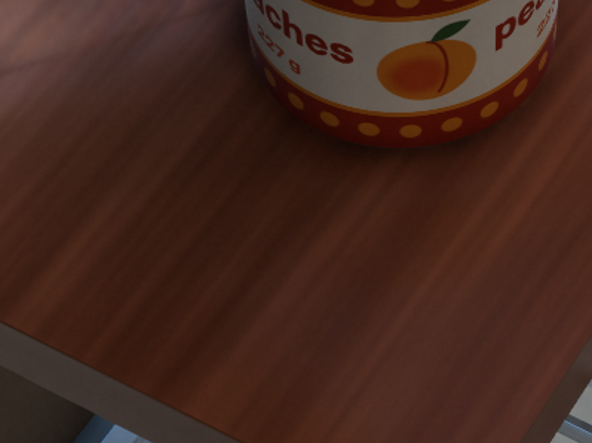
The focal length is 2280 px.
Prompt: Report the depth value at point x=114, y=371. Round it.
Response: Roughly 43 centimeters

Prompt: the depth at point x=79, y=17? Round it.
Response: Roughly 48 centimeters

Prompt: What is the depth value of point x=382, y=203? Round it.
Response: Roughly 45 centimeters

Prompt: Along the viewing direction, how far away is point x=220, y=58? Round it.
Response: Roughly 48 centimeters

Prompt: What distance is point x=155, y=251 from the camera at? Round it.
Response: Roughly 45 centimeters

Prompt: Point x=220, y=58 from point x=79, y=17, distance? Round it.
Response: Roughly 3 centimeters

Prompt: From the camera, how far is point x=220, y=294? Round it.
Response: Roughly 44 centimeters

